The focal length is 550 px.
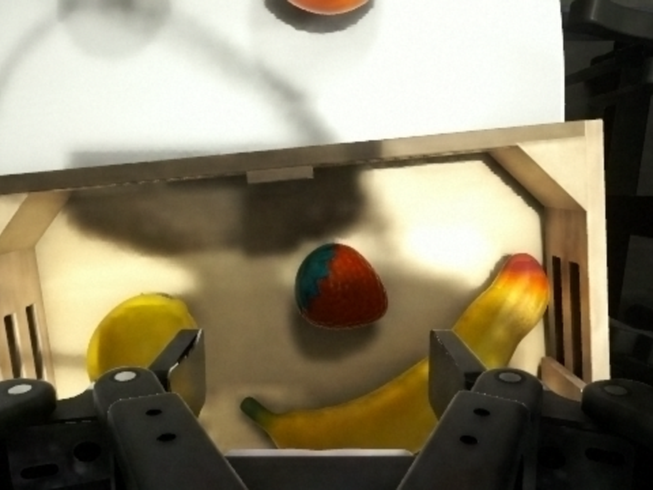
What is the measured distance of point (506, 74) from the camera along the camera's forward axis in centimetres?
29.8

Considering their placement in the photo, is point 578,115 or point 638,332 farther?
point 578,115

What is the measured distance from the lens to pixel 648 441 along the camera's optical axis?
93mm

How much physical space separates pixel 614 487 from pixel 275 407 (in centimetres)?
23.2

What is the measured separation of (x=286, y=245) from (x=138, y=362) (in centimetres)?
9.8

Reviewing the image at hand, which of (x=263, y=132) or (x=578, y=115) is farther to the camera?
(x=578, y=115)

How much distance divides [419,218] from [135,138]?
0.534ft

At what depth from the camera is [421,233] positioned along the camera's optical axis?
0.30 m

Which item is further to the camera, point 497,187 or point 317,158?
point 497,187

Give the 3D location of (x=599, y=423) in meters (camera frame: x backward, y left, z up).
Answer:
(-0.102, -0.050, -0.033)

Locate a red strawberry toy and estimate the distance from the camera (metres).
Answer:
(343,304), 0.265 metres

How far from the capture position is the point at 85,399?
11.2 centimetres

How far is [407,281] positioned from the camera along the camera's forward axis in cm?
30.5

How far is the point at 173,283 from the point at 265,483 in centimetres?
24.0

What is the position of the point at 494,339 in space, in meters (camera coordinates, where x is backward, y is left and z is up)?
(-0.277, -0.084, -0.048)

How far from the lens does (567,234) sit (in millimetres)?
276

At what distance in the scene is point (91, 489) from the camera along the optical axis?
0.344 feet

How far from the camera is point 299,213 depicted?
0.30m
